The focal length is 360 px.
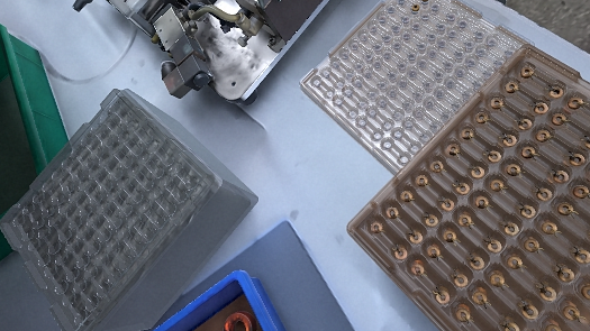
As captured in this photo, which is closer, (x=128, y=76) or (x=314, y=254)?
(x=314, y=254)

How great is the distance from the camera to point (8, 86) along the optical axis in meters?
0.73

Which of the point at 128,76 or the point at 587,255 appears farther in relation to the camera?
the point at 128,76

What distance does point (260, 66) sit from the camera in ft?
1.63

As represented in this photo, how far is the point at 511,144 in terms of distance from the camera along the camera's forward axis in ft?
0.91

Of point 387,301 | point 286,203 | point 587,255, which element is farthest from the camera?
point 286,203

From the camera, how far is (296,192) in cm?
47.5

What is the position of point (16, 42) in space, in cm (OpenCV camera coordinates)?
(-51.2, -23.0, 69.0)

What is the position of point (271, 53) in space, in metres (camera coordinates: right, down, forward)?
(-0.031, -0.156, 0.495)

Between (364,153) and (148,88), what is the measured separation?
0.39 metres

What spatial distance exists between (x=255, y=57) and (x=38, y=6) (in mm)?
593

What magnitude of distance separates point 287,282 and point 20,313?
43.2 cm

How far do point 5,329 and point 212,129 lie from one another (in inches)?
17.21

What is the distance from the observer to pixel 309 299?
1.422 ft

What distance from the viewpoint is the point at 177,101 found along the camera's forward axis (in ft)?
1.92

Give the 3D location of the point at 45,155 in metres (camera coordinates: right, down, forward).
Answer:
(-0.374, -0.016, 0.566)

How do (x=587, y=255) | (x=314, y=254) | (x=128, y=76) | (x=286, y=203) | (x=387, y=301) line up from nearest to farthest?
(x=587, y=255)
(x=387, y=301)
(x=314, y=254)
(x=286, y=203)
(x=128, y=76)

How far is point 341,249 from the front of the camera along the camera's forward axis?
435mm

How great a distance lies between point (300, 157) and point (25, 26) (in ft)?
2.31

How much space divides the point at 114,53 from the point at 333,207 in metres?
0.50

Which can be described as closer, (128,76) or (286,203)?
(286,203)

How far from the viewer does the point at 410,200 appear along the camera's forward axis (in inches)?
11.61

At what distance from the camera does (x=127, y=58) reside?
2.138 ft
